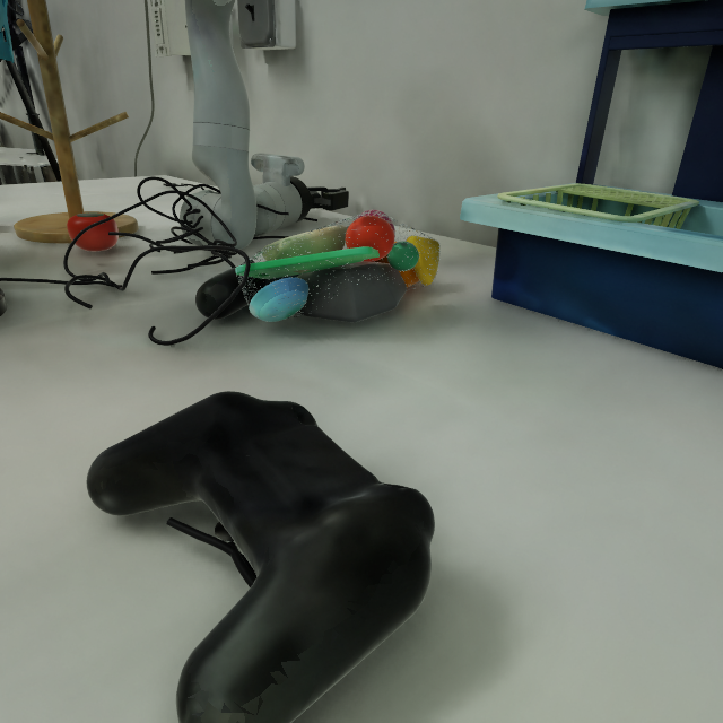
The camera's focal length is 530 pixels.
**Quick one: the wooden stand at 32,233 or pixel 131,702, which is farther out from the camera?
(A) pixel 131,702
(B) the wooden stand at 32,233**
B

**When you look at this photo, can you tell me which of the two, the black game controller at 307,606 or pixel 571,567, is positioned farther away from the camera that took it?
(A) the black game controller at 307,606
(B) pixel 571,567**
B

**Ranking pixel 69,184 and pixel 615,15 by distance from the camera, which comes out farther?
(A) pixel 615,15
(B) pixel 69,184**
B

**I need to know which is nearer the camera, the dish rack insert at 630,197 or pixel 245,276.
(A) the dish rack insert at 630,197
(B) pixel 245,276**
B

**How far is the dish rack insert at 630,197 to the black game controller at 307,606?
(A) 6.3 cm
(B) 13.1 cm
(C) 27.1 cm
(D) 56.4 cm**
D

